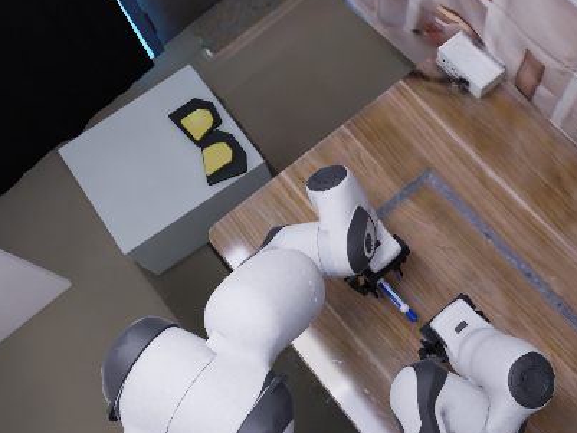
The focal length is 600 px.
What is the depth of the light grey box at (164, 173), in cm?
202.3
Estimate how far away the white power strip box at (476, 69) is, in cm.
133.8
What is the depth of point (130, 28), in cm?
223.2
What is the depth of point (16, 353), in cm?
223.1
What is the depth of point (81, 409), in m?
2.14
